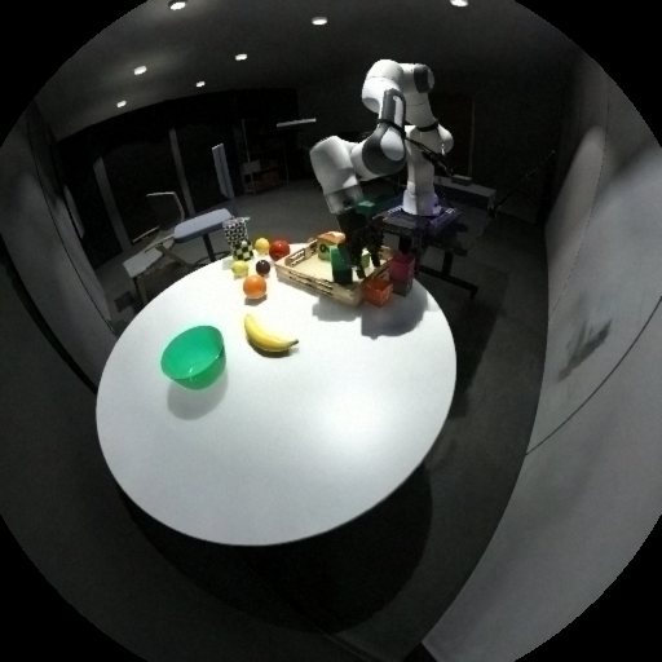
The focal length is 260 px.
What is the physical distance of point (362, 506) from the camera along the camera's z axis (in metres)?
0.332

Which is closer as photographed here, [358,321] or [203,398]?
[203,398]

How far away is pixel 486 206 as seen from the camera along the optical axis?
122.2cm

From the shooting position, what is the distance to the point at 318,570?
2.331 ft

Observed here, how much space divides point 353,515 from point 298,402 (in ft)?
0.763

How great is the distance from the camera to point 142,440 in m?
0.416

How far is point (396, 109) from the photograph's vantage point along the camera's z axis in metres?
0.428

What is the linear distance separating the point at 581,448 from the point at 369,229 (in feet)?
3.120

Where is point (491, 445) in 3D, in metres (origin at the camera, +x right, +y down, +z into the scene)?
(0.788, 0.560, 1.021)

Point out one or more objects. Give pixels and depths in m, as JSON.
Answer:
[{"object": "yellow banana", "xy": [250, 323], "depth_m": 0.606}, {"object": "pink block", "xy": [397, 266], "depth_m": 0.648}, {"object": "orange block", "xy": [382, 290], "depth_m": 0.639}, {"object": "green bowl", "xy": [201, 353], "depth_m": 0.567}]

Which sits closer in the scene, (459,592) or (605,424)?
(605,424)

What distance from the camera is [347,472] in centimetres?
37.6

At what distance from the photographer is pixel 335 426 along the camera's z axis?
17.33 inches

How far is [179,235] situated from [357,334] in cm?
154.6

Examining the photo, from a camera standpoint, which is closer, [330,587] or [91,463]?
[91,463]

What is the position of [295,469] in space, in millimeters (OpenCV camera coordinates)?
(-58, 228, 383)

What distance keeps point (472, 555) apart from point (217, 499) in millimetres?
1046

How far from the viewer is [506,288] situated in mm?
1932
